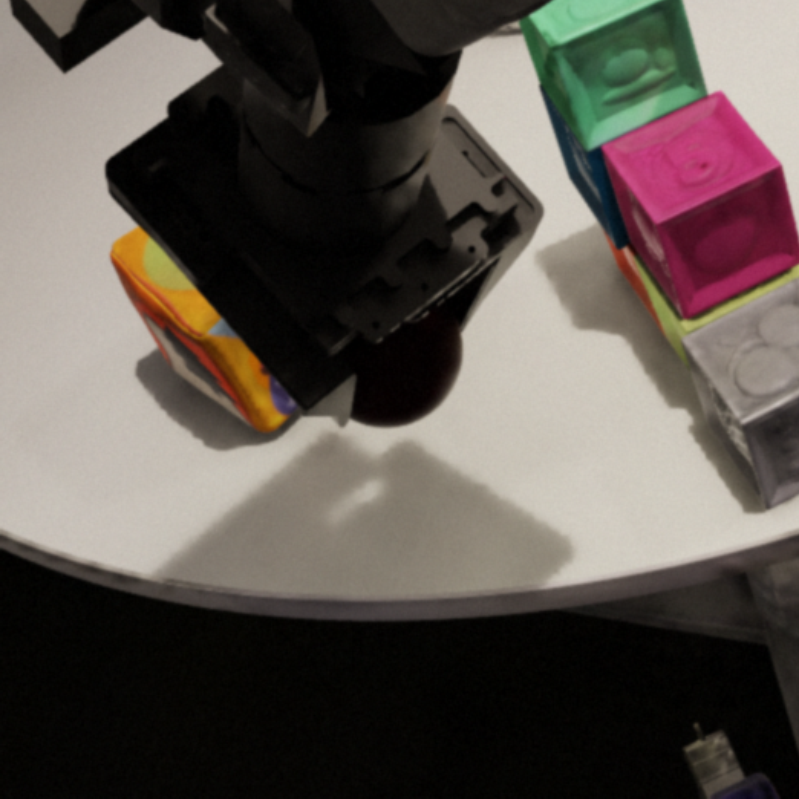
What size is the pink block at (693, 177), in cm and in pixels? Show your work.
Real span ≈ 7.5 cm
Edge pixels: (665, 116), (746, 289)
Span in pixels = √((746 - 665)² + (289 - 116)²) = 191 px
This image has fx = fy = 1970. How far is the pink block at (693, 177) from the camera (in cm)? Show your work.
Depth = focal length · real span / span in pixels = 1970 · 7.5 / 191 = 77.4 cm
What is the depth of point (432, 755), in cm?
162.0
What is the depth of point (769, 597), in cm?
155.9
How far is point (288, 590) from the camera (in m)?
0.806
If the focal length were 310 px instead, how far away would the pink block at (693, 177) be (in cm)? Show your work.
Depth = focal length · real span / span in pixels = 310 · 7.5 / 191 = 12.2 cm
